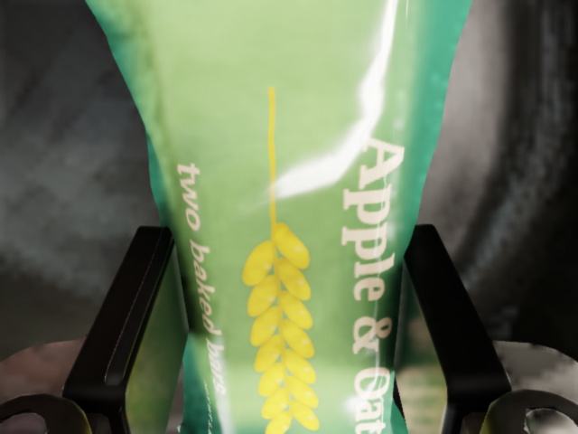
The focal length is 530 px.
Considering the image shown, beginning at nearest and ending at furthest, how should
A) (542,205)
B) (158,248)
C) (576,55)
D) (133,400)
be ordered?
(133,400), (158,248), (576,55), (542,205)

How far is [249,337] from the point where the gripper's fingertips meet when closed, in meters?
0.018

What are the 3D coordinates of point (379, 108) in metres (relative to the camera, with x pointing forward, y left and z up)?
(0.063, -0.011, 0.013)

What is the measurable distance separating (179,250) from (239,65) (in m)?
0.032

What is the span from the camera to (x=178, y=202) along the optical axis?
0.073 m

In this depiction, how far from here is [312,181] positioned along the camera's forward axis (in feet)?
0.220

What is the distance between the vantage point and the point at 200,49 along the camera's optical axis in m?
0.061

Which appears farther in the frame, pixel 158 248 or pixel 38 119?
pixel 38 119

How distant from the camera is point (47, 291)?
168 millimetres

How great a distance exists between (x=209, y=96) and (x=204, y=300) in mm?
30

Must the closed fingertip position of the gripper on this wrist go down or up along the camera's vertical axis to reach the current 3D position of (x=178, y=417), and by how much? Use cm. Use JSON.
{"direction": "down", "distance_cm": 6.6}

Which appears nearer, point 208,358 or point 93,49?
point 208,358

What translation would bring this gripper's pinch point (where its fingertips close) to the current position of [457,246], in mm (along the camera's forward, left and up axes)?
(63, -51, 0)

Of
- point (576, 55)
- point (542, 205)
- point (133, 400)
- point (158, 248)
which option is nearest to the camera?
point (133, 400)

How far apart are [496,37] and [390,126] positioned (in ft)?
0.263

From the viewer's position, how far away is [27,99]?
0.135 m

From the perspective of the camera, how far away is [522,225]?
146mm

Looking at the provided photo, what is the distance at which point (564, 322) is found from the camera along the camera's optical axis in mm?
132

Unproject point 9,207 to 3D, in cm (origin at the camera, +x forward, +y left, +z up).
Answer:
(15.2, 8.1, 0.3)

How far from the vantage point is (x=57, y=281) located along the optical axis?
0.166m

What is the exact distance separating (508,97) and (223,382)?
0.330ft

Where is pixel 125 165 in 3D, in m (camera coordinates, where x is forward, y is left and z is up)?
(0.145, 0.045, 0.014)

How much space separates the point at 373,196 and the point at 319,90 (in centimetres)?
1.6

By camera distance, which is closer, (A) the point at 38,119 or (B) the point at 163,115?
(B) the point at 163,115

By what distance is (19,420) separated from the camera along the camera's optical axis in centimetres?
5.0

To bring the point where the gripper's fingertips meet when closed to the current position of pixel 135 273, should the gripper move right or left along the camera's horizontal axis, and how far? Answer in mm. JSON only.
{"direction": "left", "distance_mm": 22}
